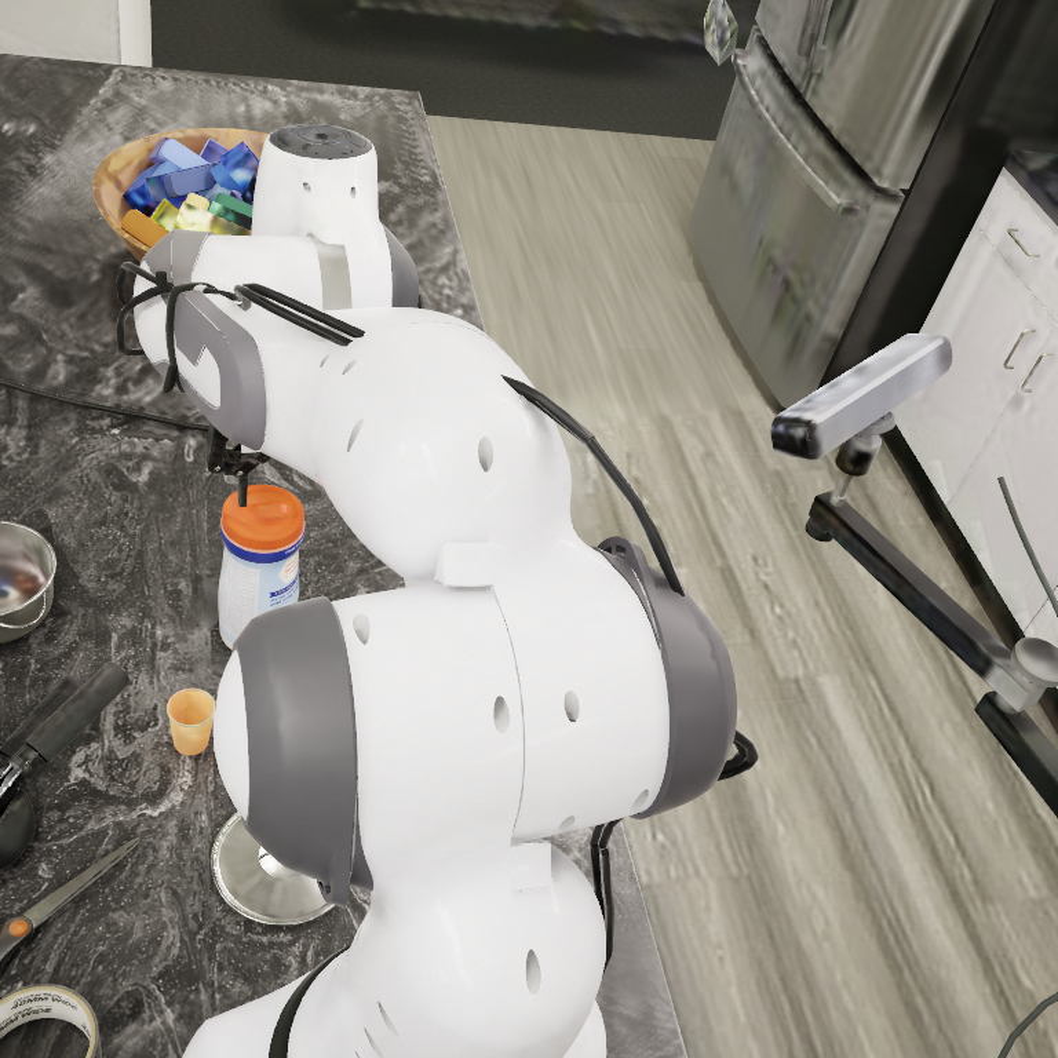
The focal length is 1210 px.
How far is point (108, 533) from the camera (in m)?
1.255
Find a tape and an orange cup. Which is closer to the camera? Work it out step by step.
Tape: pixel (68, 999), depth: about 87.9 cm
Orange cup: pixel (188, 737), depth: about 106.3 cm
Depths: 87.9 < 106.3
Closer to the camera: tape
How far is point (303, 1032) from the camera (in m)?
0.626
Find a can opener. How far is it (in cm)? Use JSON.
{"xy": [51, 730], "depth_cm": 100.6}
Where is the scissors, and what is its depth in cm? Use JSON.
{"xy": [17, 934], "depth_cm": 93.7}
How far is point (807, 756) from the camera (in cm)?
248.1
